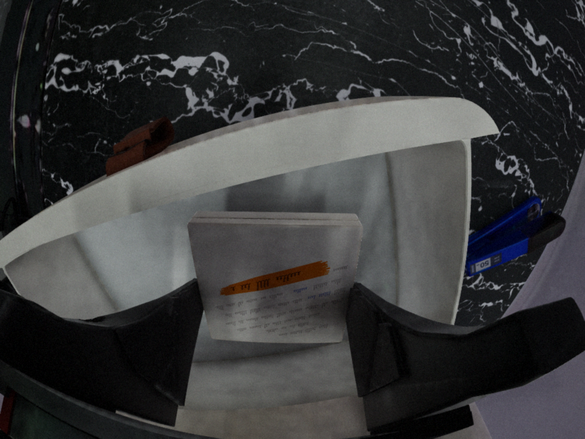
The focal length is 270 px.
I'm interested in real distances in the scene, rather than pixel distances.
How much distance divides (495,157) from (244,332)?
0.965 ft

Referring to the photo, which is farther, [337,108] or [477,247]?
[477,247]

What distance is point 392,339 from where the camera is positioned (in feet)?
0.247

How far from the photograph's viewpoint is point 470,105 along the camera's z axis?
67 millimetres

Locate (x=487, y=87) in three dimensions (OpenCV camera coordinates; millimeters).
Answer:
(196, -133, 196)

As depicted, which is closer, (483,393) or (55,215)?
(483,393)

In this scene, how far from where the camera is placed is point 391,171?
0.143 m

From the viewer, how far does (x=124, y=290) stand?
177 mm

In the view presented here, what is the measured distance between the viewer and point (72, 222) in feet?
0.259

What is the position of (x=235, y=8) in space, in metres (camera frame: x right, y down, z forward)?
(-0.047, -0.174, 0.168)

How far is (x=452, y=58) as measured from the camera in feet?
0.611

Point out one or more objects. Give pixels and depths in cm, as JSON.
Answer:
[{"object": "white square block", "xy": [241, 294], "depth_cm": 12.8}, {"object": "blue stapler", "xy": [518, 225], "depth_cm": 25.2}]

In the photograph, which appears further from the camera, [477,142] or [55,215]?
[477,142]

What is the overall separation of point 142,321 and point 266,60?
7.94 inches

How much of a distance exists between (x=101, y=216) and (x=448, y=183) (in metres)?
0.129

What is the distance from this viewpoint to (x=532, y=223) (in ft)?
0.735

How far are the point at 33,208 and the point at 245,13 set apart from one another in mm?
346

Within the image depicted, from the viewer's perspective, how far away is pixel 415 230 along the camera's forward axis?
0.430 ft
